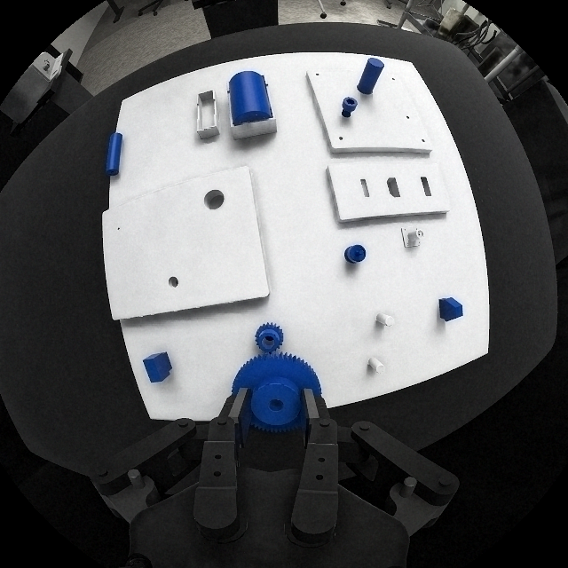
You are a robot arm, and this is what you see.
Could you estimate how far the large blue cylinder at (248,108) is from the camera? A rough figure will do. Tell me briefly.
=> Estimated at 15 cm.
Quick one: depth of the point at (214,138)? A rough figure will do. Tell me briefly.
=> Somewhere near 18 cm.
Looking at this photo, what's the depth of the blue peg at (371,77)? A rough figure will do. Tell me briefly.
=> The depth is 14 cm.
